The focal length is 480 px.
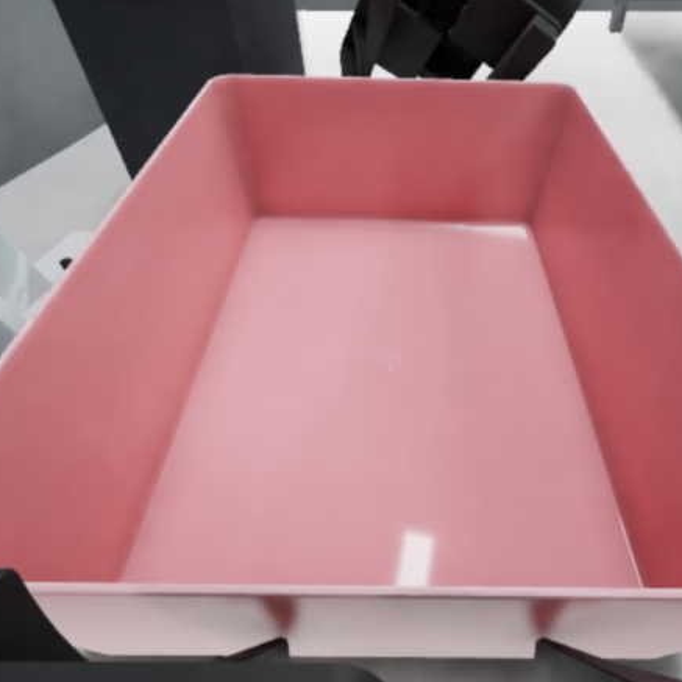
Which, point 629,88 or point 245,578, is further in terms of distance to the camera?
point 629,88

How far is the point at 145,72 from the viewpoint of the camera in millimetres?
425

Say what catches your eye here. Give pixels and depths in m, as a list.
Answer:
- pink basket (209, 400): 0.272 m

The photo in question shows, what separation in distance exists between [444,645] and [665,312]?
154 mm

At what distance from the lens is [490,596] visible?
9.8 cm

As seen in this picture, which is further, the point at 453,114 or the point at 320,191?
the point at 320,191

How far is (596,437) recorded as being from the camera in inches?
9.12

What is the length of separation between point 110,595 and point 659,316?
21.1cm

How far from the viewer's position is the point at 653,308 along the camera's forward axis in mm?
192

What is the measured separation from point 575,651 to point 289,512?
13.9 centimetres

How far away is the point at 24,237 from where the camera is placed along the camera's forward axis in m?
0.498

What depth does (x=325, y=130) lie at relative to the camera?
1.148 feet

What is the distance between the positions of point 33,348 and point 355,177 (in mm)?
259

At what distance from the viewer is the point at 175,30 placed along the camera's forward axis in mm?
396

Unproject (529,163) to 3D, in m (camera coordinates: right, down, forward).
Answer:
(0.140, -0.130, 0.345)

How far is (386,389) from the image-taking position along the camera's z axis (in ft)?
0.876

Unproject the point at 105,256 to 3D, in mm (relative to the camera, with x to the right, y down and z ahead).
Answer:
(-94, -33, 212)

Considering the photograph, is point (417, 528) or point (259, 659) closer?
point (259, 659)
